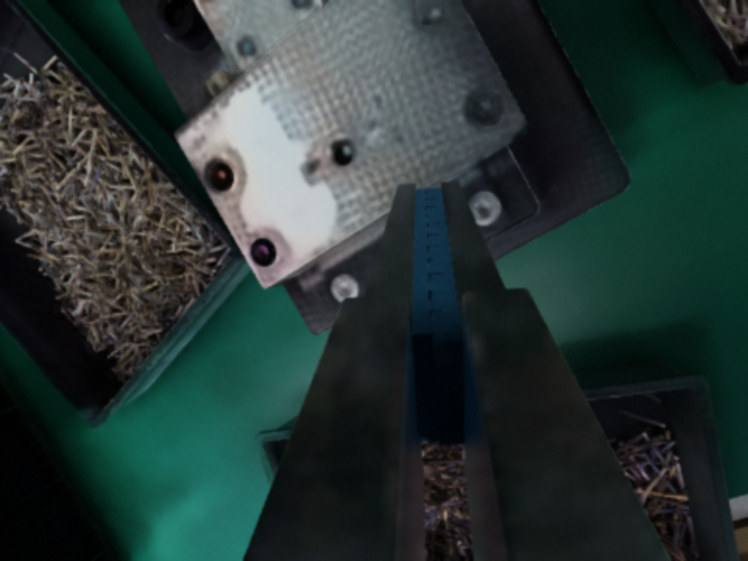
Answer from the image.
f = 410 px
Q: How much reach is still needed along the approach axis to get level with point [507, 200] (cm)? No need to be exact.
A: 4
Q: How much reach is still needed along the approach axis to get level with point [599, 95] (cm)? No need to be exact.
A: 15
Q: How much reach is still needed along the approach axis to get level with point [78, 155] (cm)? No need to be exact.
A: 21
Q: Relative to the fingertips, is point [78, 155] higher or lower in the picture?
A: higher
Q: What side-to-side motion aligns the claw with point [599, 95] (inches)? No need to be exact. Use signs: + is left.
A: -4
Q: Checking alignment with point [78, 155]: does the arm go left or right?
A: left
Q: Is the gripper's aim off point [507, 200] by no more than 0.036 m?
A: yep
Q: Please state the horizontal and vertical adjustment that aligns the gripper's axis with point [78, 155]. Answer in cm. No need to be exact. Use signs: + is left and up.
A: (24, -3)
